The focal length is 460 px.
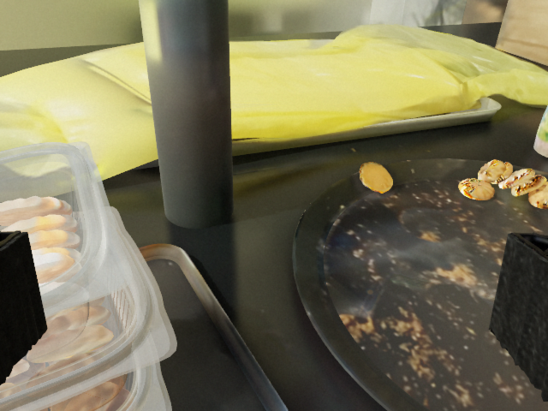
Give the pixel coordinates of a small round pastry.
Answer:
(496,169)

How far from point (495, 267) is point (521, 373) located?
0.117 m

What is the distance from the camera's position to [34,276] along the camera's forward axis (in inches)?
4.09

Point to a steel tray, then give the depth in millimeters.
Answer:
(449, 120), 681 millimeters

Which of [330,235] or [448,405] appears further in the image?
[330,235]

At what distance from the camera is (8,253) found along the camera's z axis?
9.4 cm

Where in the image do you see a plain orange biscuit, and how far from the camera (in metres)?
(375, 172), 0.527 metres

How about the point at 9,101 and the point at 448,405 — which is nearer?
the point at 448,405

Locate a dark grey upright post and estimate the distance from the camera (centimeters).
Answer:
(195, 93), 38.1 centimeters

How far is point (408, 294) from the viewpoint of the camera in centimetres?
38.1

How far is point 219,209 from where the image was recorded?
0.454 meters

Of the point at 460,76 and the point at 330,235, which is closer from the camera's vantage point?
the point at 330,235

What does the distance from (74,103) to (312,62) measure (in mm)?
411

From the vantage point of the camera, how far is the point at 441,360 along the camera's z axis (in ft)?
1.070

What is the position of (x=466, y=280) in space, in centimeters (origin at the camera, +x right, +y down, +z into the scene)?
(16.7, 6.5, 39.8)

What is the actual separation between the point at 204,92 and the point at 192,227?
0.137 m

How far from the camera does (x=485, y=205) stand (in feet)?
1.646

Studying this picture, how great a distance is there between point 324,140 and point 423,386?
1.252ft

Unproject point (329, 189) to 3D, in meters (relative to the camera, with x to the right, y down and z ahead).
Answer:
(0.060, -0.017, 0.497)

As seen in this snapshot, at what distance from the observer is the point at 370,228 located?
46.1 cm

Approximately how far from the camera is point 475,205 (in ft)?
1.645
